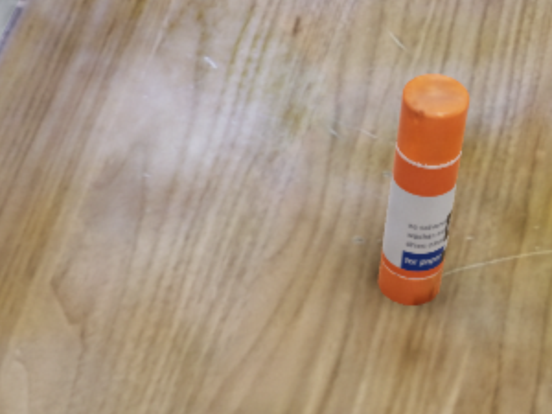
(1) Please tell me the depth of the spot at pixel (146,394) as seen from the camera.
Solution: 101.2 centimeters
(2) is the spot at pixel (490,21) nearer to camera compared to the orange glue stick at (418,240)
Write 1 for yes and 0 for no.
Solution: 0
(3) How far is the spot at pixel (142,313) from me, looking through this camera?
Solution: 104.6 centimeters
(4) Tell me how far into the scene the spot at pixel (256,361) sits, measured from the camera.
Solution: 103.0 centimeters
